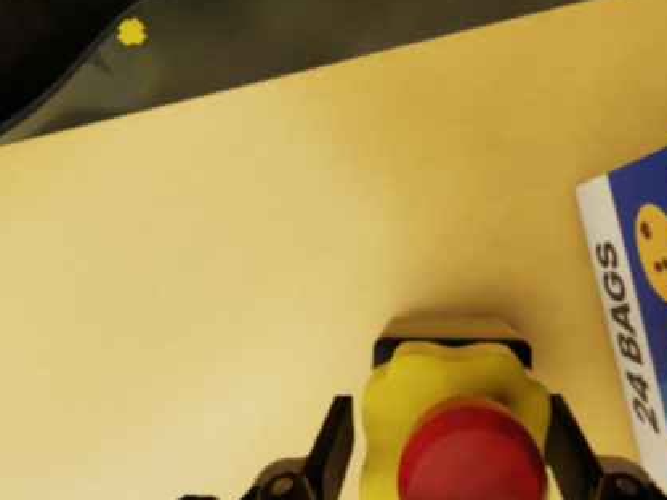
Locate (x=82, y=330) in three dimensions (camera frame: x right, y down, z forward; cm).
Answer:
(-12.4, 4.4, 25.0)

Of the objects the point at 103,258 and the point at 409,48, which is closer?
the point at 409,48

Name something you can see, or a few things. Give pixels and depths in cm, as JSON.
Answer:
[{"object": "stop button", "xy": [481, 436], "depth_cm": 8.5}]

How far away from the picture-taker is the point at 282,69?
1.291m

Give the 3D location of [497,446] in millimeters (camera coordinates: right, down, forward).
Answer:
(41, 48, 83)

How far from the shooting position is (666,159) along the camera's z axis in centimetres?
10.3

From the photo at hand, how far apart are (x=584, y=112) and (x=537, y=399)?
6.38 inches

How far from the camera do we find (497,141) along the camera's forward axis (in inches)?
7.49

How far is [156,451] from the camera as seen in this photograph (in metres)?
0.237

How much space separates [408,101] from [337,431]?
0.169 metres

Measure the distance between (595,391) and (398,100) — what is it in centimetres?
19.6

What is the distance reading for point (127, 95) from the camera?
4.670ft

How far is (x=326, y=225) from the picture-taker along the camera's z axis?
0.215m

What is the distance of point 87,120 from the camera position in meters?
1.455

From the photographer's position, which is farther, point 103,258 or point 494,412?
point 103,258

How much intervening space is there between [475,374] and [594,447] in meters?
0.130

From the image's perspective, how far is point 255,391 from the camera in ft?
0.733
